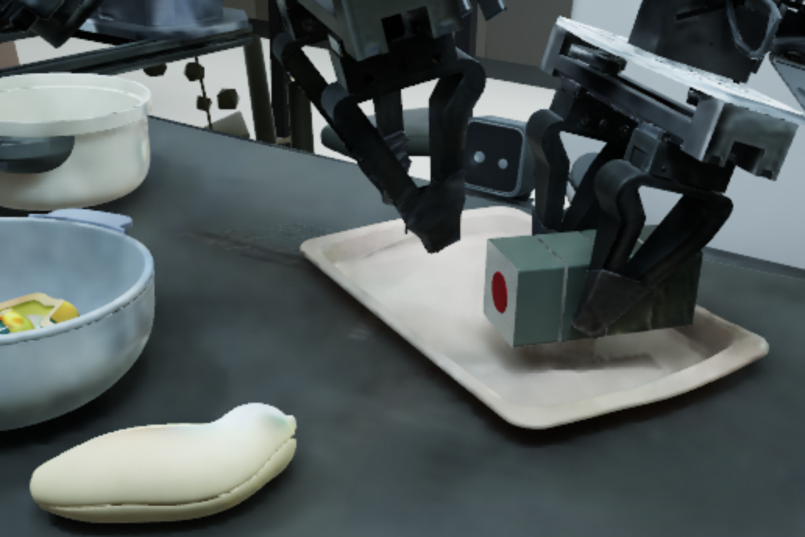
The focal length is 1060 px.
[request] Edge to edge, how wide is the banana? No need to be exact.
[reply] About 3cm.
[request] I'd like the real length of the banana, please. No need to be exact.
[reply] About 9cm.
